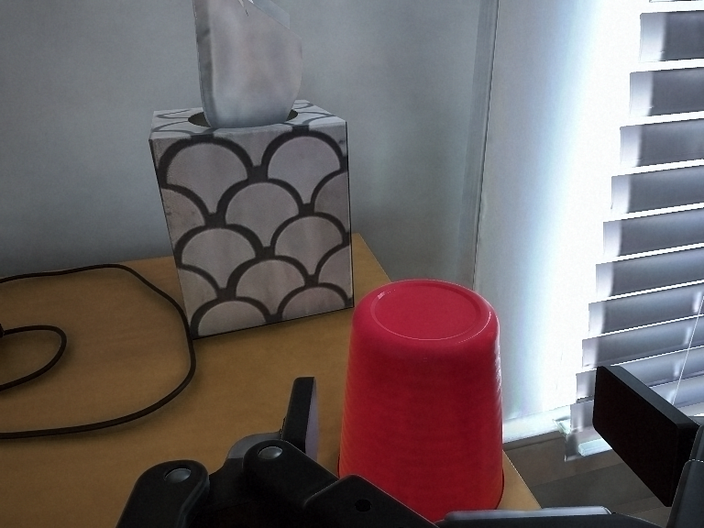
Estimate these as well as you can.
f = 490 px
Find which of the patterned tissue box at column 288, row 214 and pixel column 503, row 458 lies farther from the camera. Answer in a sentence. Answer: Given the patterned tissue box at column 288, row 214 and pixel column 503, row 458, the farther one from the lens is the patterned tissue box at column 288, row 214.
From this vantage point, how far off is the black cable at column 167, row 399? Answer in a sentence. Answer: The photo places the black cable at column 167, row 399 at a depth of 26.0 cm.
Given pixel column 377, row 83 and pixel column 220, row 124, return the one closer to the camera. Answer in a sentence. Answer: The nearer to the camera, of pixel column 377, row 83 and pixel column 220, row 124, is pixel column 220, row 124.
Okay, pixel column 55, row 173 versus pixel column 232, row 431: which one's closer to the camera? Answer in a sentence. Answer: Checking pixel column 55, row 173 against pixel column 232, row 431, the one with less depth is pixel column 232, row 431.
